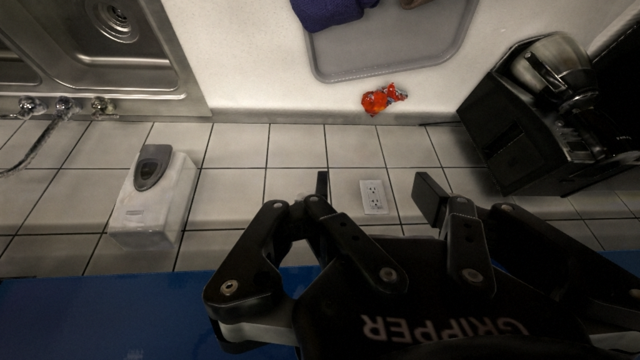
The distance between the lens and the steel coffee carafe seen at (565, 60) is five hundred thirty-nine millimetres.
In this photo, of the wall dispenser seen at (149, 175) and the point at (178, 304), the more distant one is the wall dispenser seen at (149, 175).
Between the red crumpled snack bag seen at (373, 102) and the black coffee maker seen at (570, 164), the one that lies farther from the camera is the red crumpled snack bag.
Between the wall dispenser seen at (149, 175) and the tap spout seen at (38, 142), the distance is three hundred sixty-five millimetres.
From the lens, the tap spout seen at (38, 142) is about six hundred millimetres away.
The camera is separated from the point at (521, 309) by sixty-four millimetres.
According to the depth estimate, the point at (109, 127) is seven hundred forty-seven millimetres from the camera.
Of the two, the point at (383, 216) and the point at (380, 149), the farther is the point at (380, 149).
